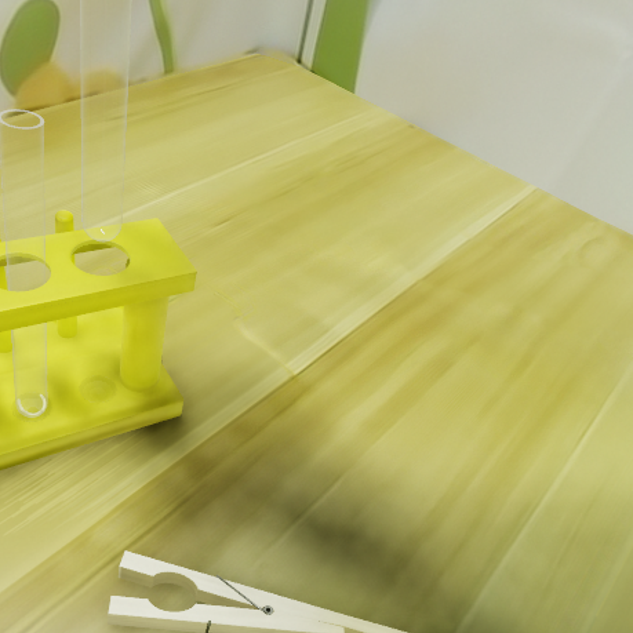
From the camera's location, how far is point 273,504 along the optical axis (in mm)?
290

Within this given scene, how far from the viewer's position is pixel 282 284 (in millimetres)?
419

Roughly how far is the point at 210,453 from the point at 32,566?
0.318 feet

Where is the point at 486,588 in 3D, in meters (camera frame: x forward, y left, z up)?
(0.286, -0.075, -0.123)

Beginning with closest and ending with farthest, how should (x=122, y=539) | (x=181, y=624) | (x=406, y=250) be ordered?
(x=181, y=624) → (x=122, y=539) → (x=406, y=250)

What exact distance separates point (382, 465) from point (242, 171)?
28.1cm

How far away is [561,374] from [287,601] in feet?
0.820

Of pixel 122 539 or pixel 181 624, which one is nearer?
pixel 181 624

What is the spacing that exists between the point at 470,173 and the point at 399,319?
23.8cm

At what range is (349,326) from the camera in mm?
405

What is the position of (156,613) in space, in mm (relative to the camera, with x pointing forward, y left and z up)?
(226, 61, -113)

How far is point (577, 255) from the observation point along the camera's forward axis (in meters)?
0.541

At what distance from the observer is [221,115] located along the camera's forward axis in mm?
581

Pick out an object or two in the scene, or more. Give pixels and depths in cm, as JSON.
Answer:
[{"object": "empty glass test tube", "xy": [15, 133], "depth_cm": 20.3}, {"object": "wooden test tube holder", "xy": [319, 628], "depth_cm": 24.0}]

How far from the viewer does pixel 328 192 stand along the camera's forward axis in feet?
1.719

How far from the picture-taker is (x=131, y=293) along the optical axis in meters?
0.246

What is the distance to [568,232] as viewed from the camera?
56.8 cm
